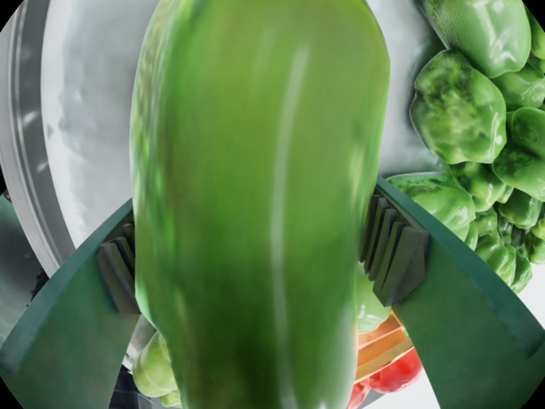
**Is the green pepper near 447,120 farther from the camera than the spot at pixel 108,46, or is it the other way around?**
green pepper near 447,120

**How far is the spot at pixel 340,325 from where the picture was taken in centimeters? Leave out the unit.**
4

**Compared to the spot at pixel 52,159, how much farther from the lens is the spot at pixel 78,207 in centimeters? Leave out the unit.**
2

